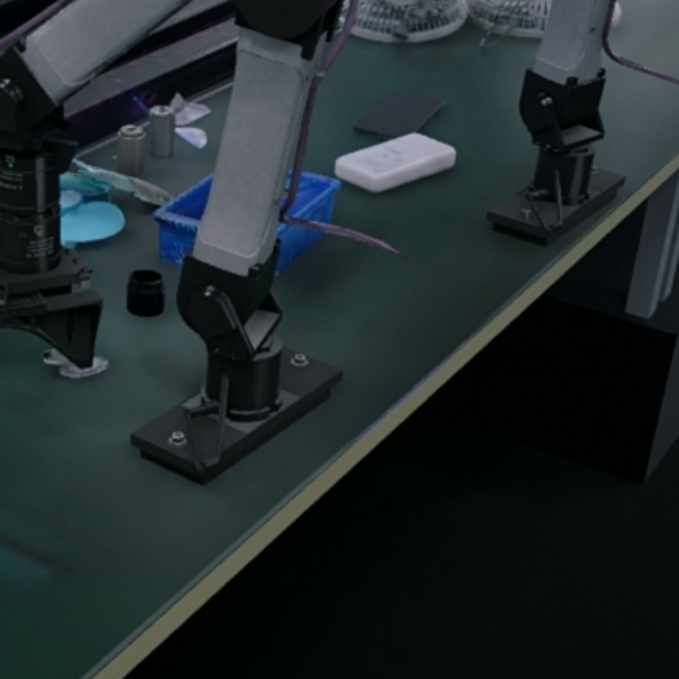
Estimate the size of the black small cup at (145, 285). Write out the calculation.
Real size ≈ 5.0 cm
Edge pixels: (145, 268), (145, 316)
Apparent size = 316 - 268 = 48 px
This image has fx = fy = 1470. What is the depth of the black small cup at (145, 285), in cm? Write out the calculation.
Distance = focal length × real size / apparent size = 1470 × 5.0 / 48 = 153.1 cm
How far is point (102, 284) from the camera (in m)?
1.499
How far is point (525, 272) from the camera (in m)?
1.564
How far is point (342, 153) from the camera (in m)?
1.843
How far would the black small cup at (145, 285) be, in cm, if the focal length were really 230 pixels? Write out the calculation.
Distance = focal length × real size / apparent size = 230 × 5.0 / 48 = 24.0 cm
